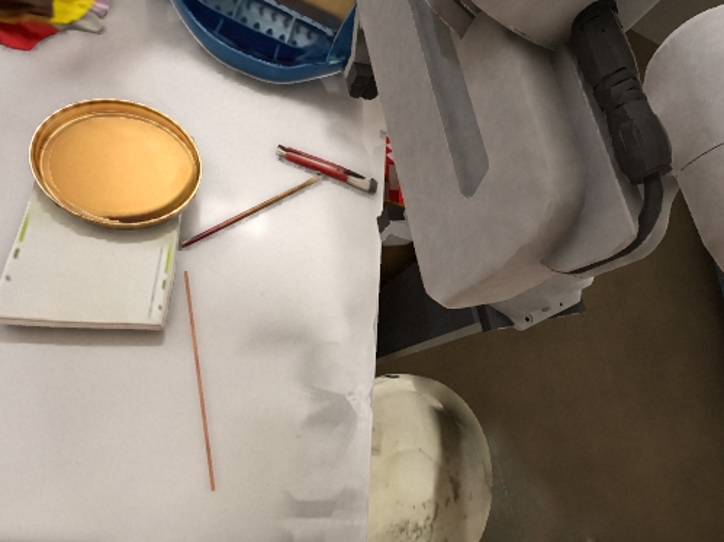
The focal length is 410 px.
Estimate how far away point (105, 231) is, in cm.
40.5
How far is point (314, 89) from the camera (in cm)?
60.1
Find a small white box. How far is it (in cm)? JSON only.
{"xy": [96, 277], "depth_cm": 39.0}
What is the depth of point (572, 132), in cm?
10.8
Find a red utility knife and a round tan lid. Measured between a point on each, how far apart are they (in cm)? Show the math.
Red utility knife: at (327, 170), depth ≈ 55.5 cm
Round tan lid: at (116, 181), depth ≈ 42.1 cm
Gap in the image plane ≈ 19.7 cm
Depth gap = 55.5 − 42.1 = 13.4 cm
Distance = √(gap in the image plane² + depth gap²) = √(19.7² + 13.4²) = 23.8 cm
